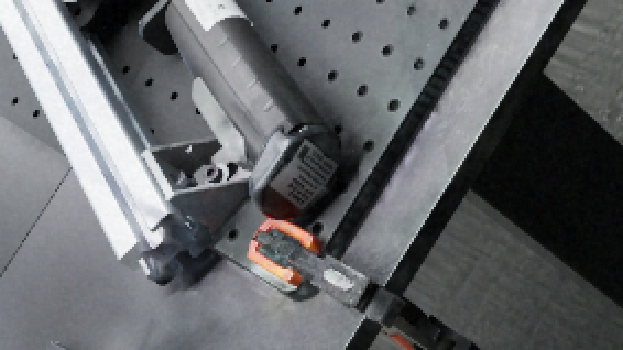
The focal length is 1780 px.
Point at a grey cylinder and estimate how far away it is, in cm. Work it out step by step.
Pixel: (274, 126)
Endpoints: (191, 97), (268, 45)
Size in pixels = sqrt((268 - 191)^2 + (97 - 45)^2) = 93 px
Actual size ≈ 5.2 cm
Distance from the camera = focal length * actual size / size in pixels = 1780 * 5.2 / 93 = 99.5 cm
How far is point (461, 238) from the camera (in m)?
1.866
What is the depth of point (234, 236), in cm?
96.9
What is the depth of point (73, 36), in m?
1.058
